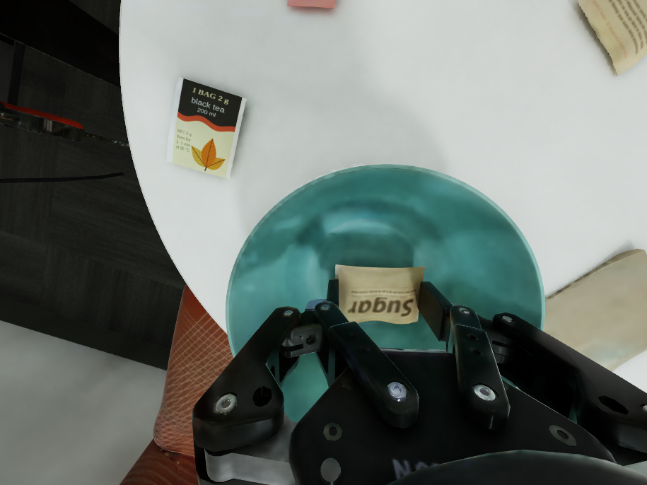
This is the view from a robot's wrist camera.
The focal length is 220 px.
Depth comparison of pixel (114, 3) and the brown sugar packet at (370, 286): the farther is pixel (114, 3).
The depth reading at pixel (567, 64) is 6 inches.
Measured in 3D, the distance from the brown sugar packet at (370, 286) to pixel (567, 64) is 9 inches.
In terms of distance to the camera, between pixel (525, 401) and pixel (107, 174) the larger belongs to pixel (107, 174).
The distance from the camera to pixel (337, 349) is 4 inches.
